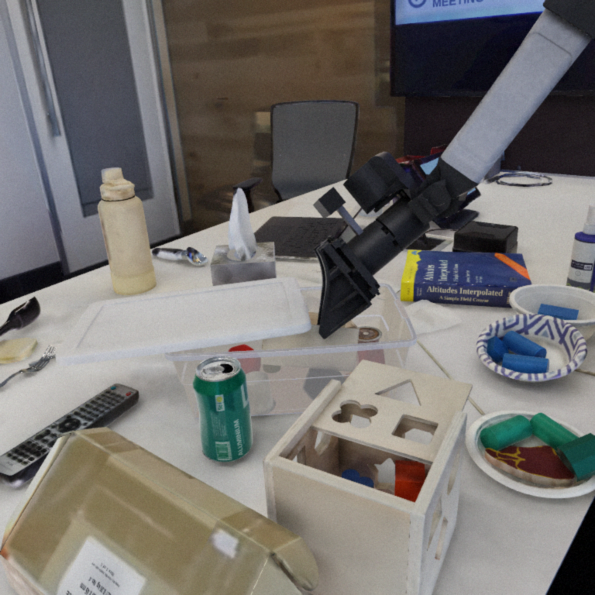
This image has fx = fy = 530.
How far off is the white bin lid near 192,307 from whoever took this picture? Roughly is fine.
0.80 m
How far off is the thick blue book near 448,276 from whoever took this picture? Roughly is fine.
1.05 m
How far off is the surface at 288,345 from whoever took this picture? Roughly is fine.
0.73 m
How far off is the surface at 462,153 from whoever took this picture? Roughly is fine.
0.62 m
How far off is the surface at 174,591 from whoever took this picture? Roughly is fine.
0.40 m
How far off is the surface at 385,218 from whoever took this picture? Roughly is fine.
0.70 m
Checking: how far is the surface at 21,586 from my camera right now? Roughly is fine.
0.48 m
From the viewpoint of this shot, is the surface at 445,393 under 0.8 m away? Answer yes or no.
yes
